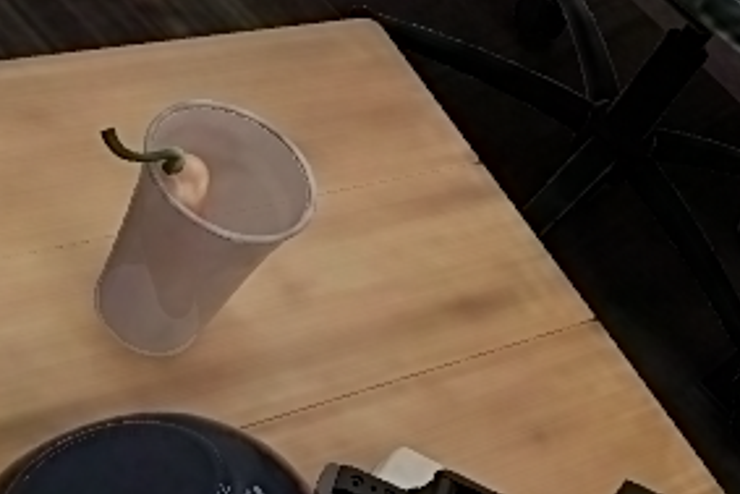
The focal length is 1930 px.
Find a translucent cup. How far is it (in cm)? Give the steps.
Position in the image: (166, 254)
Edges: (97, 311), (274, 126)
Size in the image = sqrt((274 - 97)^2 + (311 - 126)^2) = 256 px
Actual size ≈ 14.9 cm
Distance from the camera = focal length * actual size / size in the image = 1930 * 14.9 / 256 = 112.3 cm
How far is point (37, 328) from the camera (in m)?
1.104
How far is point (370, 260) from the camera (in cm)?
127.3
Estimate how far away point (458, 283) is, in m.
1.297
